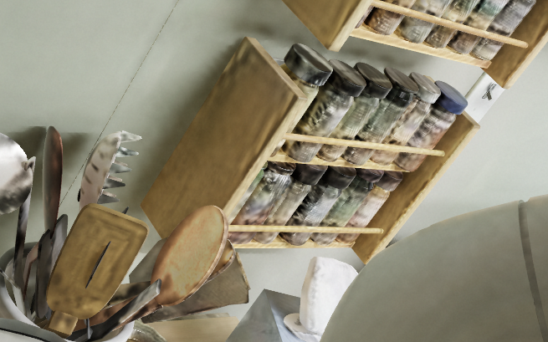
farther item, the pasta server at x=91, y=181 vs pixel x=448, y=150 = pixel x=448, y=150
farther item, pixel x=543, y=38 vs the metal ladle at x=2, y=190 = pixel x=543, y=38
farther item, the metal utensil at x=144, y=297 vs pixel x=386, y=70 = pixel x=386, y=70
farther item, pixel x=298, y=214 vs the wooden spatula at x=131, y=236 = pixel x=298, y=214
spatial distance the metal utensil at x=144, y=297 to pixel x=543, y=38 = 53.2 cm
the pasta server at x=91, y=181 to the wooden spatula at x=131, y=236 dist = 10.5 cm
